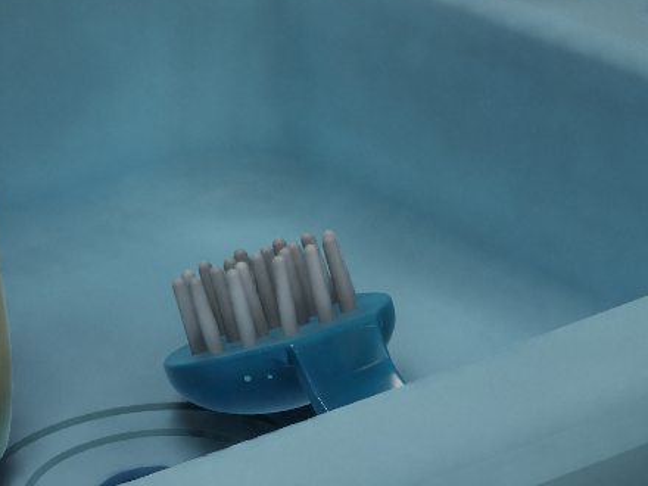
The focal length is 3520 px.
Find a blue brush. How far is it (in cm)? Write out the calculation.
Location: (259, 358)
Edges: (188, 342), (394, 311)
Size in the image = √((394 - 188)² + (342 - 311)²) = 208 px
Real size ≈ 3.5 cm
Depth = focal length × real size / size in the image = 3520 × 3.5 / 208 = 59.2 cm
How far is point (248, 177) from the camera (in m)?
0.687
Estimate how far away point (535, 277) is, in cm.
62.0
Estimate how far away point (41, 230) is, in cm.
67.2
